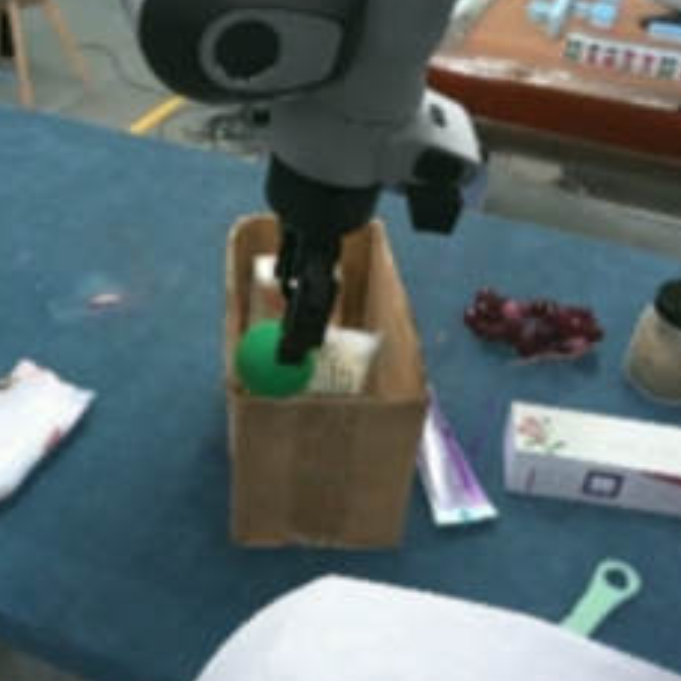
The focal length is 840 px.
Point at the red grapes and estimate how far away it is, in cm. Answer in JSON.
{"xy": [489, 316], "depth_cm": 85.2}
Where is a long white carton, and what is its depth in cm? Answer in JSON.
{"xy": [608, 459], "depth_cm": 67.7}
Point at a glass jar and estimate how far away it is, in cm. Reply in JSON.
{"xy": [673, 373], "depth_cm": 77.5}
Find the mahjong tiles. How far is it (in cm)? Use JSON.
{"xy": [625, 55], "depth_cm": 152.2}
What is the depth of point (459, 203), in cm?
50.8
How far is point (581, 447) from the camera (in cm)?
68.6
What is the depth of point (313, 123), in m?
0.472
